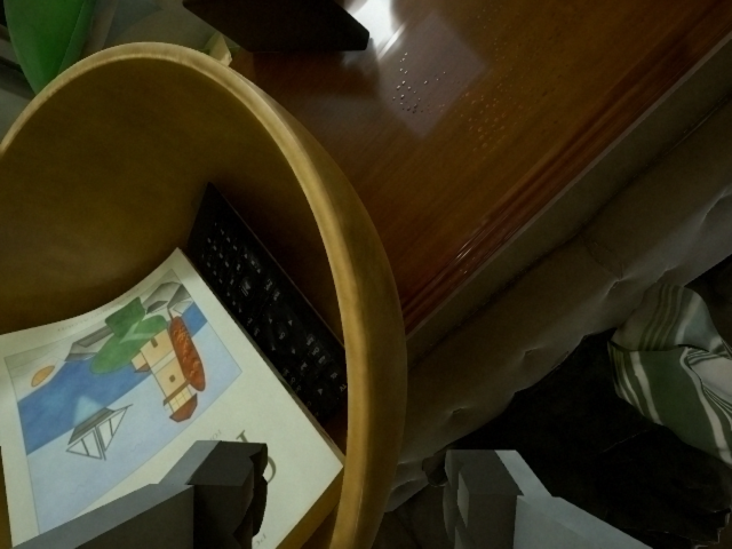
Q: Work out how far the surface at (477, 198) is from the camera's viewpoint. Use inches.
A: It's roughly 8.4 in from the lens.
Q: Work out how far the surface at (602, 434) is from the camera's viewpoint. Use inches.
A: It's roughly 24.4 in from the lens.
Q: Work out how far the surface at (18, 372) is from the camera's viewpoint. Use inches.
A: It's roughly 8.2 in from the lens.
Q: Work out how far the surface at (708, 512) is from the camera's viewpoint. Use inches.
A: It's roughly 22.0 in from the lens.
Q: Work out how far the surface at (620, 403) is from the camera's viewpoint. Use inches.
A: It's roughly 24.3 in from the lens.
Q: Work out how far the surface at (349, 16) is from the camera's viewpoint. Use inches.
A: It's roughly 9.1 in from the lens.
